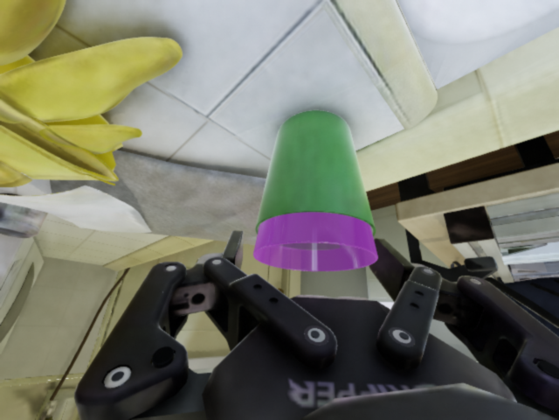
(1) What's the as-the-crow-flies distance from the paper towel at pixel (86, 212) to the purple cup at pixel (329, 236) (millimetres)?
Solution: ~289 mm.
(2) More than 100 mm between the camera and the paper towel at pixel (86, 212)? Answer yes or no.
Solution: Yes.
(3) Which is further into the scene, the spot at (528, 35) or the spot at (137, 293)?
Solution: The spot at (528, 35).
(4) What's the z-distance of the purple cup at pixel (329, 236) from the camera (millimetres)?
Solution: ~119 mm.
